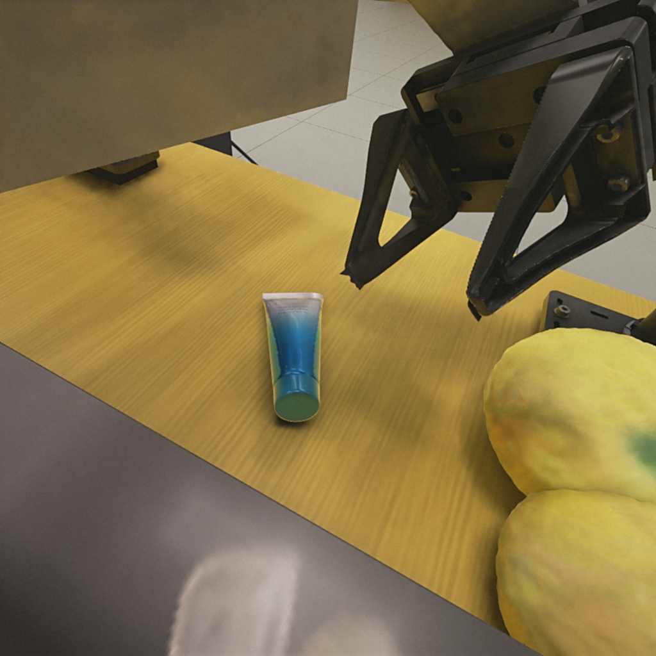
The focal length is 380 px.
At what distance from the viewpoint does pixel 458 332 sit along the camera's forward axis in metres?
0.347

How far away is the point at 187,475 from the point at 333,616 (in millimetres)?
53

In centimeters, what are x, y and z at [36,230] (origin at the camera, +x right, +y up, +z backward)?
(-29.8, 9.9, -38.4)

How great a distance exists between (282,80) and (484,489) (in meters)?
0.327

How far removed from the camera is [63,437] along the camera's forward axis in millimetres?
113

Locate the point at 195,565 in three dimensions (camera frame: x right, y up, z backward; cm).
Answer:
(-3.3, -6.0, -9.4)

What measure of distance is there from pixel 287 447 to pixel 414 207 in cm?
17.2

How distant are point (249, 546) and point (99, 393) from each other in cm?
22.3

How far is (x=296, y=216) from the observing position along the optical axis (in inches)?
17.80

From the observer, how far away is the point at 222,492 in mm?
107

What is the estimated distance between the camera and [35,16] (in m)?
0.168

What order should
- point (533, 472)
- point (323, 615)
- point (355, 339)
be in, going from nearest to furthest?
point (323, 615)
point (533, 472)
point (355, 339)

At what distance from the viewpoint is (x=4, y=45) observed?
0.165m

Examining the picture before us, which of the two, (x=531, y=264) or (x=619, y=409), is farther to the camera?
(x=619, y=409)

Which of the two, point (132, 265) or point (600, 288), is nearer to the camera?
point (132, 265)

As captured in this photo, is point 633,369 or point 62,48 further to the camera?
point 633,369

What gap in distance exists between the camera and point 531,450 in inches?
8.11

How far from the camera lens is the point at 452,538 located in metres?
0.228

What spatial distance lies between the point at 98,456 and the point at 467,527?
8.46 inches

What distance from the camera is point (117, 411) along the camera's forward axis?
0.120 meters

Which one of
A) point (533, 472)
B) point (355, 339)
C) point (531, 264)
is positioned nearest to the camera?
point (531, 264)

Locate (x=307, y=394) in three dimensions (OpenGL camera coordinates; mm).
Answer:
(-13, -43, -246)

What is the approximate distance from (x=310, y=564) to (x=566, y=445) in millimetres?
159
